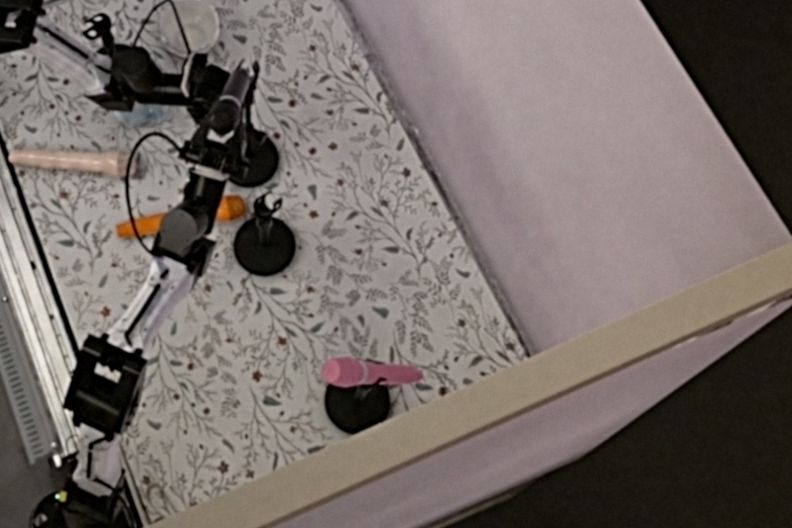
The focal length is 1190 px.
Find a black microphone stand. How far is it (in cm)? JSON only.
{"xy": [268, 233], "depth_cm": 208.5}
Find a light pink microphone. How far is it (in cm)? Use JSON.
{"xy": [24, 156], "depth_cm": 219.5}
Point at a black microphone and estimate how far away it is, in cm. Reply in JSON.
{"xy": [229, 108], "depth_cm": 168.4}
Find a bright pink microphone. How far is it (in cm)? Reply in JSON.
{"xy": [345, 370], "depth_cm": 177.7}
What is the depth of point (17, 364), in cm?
205.8
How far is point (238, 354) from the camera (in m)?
2.08
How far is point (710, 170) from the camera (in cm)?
128.1
